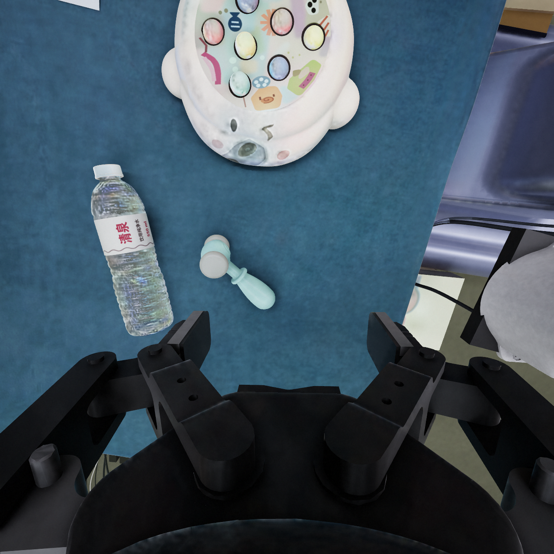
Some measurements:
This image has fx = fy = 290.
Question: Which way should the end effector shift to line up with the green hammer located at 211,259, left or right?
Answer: Left

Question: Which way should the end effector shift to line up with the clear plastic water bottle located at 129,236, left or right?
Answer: Left

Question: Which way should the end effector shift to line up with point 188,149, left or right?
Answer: Left

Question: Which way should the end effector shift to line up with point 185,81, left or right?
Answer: Left

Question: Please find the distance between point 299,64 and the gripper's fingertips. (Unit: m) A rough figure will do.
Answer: 0.29m

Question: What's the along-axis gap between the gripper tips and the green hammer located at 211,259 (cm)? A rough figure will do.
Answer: 18cm

